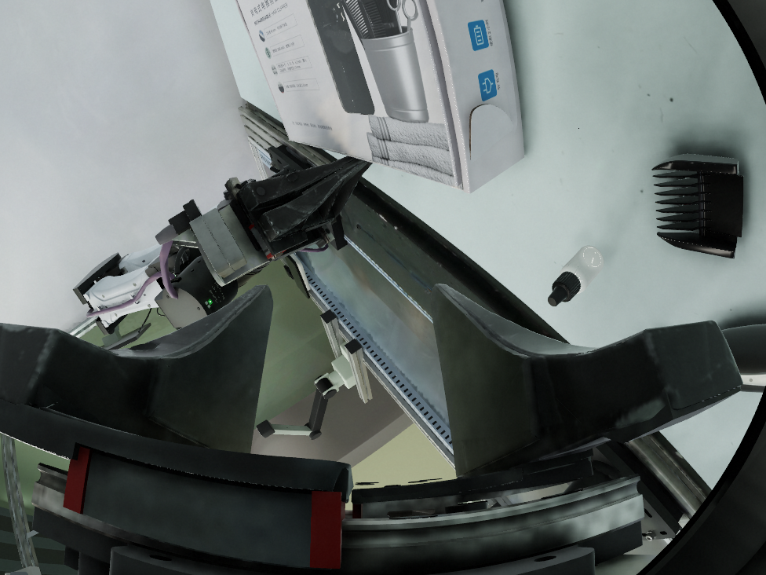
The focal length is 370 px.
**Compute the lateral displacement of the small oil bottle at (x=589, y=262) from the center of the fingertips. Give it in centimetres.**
Roughly 15.4cm to the right.

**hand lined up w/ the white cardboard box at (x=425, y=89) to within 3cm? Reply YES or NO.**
NO

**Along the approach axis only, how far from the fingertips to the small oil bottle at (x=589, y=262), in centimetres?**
4.0cm.

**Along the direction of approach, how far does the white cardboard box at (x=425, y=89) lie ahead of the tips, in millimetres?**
About 109mm.

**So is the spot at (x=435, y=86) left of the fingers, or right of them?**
Right!

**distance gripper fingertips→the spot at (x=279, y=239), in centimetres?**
16.1cm in a straight line.

